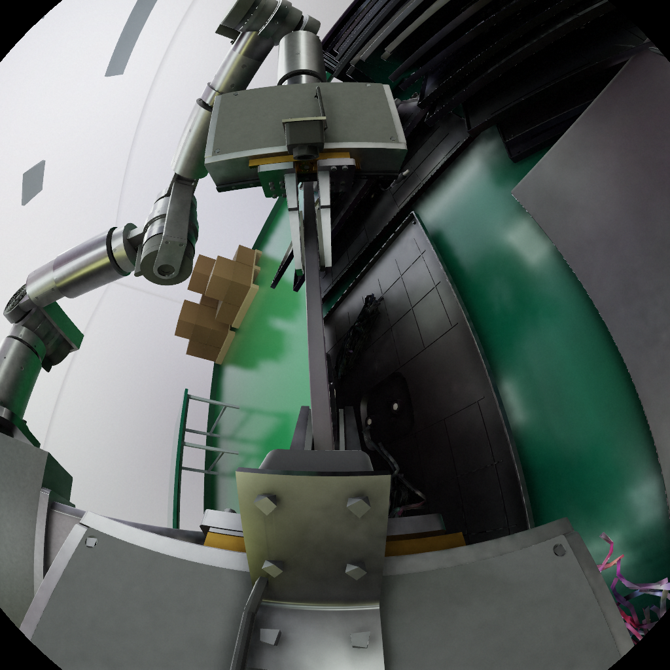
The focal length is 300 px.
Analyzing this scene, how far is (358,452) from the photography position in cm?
6.2

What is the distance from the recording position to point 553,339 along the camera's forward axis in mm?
171

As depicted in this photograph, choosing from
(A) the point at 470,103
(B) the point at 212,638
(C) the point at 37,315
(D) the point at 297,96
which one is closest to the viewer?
(B) the point at 212,638

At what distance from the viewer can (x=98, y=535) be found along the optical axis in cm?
5.2

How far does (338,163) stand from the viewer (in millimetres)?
185

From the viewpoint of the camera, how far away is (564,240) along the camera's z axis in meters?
0.157

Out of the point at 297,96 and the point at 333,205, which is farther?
the point at 333,205

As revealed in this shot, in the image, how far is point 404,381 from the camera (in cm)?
28.6

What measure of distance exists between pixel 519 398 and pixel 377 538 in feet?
0.614

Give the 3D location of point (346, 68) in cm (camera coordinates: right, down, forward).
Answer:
(2.0, -45.5, 36.4)

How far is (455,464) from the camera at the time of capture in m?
0.201

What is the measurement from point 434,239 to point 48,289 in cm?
57.9

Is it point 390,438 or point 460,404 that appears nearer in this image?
point 460,404

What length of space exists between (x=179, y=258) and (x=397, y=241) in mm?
271

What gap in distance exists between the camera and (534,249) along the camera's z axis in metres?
0.197

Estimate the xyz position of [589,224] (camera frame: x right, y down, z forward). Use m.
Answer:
(0.171, -0.074, 0.138)

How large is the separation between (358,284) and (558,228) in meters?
0.268

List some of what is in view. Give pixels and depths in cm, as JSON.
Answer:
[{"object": "flat rectangular panel", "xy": [320, 364], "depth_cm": 14.4}]
